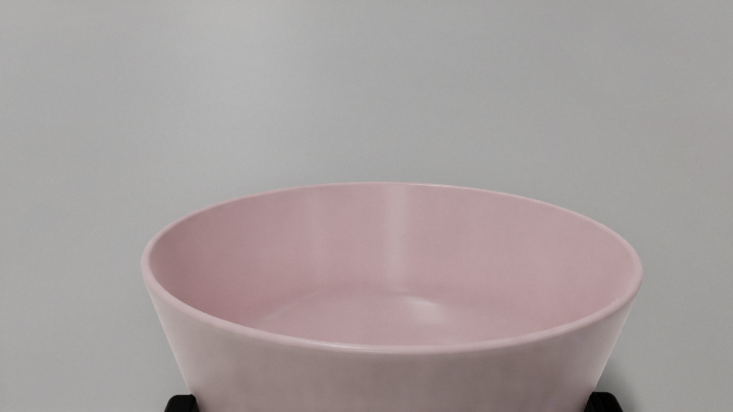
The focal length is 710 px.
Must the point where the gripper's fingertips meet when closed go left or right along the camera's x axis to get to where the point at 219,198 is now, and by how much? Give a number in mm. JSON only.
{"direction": "left", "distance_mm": 65}

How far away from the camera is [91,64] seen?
364 millimetres

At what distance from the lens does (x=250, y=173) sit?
298mm

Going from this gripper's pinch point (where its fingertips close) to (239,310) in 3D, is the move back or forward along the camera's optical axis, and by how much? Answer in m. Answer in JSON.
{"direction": "forward", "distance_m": 0.033}

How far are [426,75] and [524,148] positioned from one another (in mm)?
74

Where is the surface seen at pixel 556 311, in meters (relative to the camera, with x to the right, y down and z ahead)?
(0.053, 0.030, 0.198)

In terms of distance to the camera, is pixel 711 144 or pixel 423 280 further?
pixel 711 144

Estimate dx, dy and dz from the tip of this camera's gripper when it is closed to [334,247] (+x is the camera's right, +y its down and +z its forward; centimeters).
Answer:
(-1.6, -3.2, 5.4)

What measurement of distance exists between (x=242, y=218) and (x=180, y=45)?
203mm

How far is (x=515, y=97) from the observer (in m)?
0.348

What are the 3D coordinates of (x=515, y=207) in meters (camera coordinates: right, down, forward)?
(0.045, 0.000, 0.216)

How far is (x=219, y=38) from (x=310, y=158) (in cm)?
12.3

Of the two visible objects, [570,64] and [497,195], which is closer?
[497,195]

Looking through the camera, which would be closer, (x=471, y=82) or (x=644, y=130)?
(x=644, y=130)

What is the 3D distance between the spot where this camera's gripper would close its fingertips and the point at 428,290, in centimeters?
5.9

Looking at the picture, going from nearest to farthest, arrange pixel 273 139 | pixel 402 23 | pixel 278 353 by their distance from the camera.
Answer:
1. pixel 278 353
2. pixel 273 139
3. pixel 402 23

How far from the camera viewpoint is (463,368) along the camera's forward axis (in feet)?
0.401

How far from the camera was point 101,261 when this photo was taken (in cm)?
25.6

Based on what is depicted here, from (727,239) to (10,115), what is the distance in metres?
0.313

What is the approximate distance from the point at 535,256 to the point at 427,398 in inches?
3.73

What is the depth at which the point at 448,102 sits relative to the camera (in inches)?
13.50

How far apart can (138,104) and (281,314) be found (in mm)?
165

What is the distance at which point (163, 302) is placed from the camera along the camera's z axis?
141 millimetres

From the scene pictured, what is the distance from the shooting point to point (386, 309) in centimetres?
22.8

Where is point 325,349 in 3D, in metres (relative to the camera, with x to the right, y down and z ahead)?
(-0.007, 0.024, 0.121)

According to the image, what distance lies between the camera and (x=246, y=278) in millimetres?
211

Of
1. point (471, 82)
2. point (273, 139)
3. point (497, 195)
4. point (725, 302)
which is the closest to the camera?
point (497, 195)
